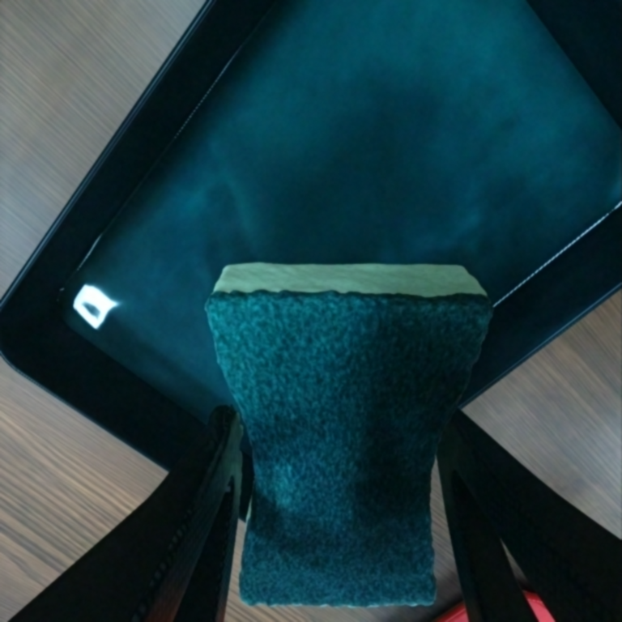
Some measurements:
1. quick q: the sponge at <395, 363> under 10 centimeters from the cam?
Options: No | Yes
Yes
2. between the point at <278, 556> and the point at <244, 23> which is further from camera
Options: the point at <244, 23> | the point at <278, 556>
the point at <244, 23>
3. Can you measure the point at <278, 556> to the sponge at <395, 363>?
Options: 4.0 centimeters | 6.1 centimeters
6.1 centimeters
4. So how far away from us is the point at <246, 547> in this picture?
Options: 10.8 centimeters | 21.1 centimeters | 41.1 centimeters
10.8 centimeters
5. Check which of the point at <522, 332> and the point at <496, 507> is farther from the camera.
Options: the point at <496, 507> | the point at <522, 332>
the point at <522, 332>
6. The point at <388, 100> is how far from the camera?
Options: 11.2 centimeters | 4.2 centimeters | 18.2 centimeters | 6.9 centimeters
18.2 centimeters
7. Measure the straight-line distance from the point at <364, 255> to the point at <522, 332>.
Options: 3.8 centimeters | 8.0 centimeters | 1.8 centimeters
8.0 centimeters
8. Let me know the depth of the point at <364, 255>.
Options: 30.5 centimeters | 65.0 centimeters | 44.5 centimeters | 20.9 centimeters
20.9 centimeters
